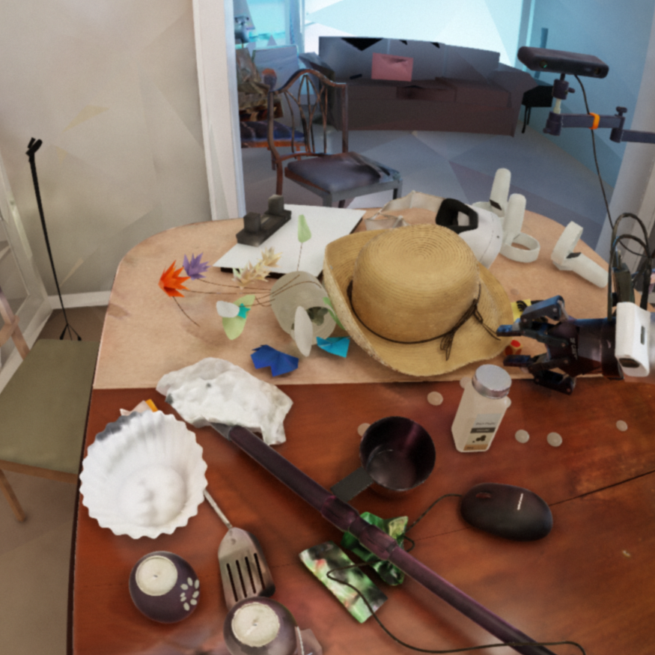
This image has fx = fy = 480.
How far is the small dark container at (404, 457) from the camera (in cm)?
52.1
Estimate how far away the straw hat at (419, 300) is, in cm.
68.1
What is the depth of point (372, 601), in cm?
42.9
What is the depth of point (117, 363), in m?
0.676
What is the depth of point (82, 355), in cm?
119.7
